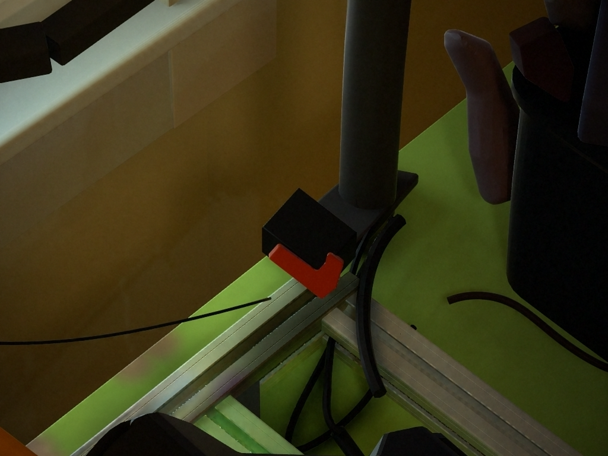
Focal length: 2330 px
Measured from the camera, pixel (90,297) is two hundred twenty-three centimetres away.
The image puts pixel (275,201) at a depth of two hundred thirty-nine centimetres.
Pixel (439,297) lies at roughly one hundred sixty-four centimetres from the camera.
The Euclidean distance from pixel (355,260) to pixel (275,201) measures seventy-five centimetres.
